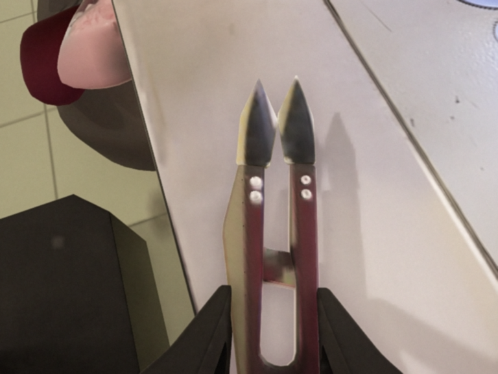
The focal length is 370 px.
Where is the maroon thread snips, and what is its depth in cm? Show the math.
Location: (247, 206)
Edge pixels: (222, 227), (317, 224)
Apparent size = √((317 − 222)² + (227 − 224)²) = 95 px
True size ≈ 2.9 cm
Distance = focal length × true size ÷ apparent size = 370 × 2.9 ÷ 95 = 11.3 cm
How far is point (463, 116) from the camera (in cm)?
15.5
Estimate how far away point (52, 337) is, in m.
0.618
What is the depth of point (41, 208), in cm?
71.7
